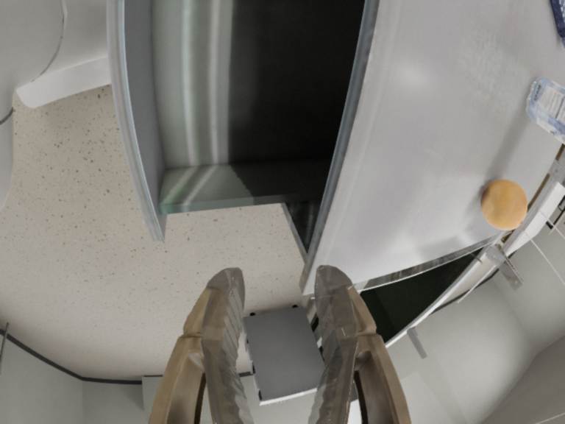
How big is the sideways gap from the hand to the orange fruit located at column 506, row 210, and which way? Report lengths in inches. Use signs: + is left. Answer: -11.1
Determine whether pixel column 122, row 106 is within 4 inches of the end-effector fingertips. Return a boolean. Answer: False
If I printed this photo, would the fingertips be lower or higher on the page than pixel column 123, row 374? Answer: Higher
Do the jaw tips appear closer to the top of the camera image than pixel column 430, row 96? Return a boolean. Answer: False
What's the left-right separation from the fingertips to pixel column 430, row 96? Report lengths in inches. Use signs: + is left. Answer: -4.3
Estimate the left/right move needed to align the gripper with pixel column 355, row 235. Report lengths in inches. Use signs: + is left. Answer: -2.9
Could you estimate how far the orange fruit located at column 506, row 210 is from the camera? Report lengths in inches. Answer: 8.4
